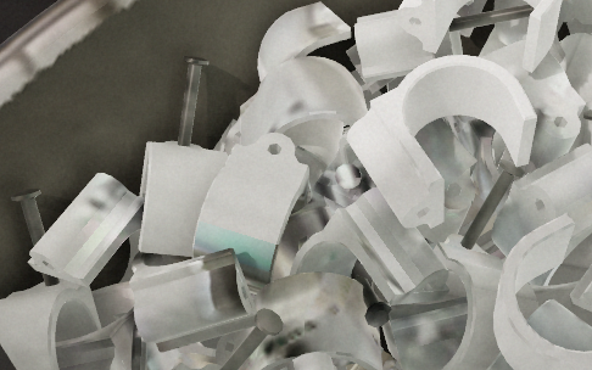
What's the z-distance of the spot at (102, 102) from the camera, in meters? 0.128 m.
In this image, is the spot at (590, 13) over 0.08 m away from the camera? Yes.
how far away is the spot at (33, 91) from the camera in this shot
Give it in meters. 0.121 m.
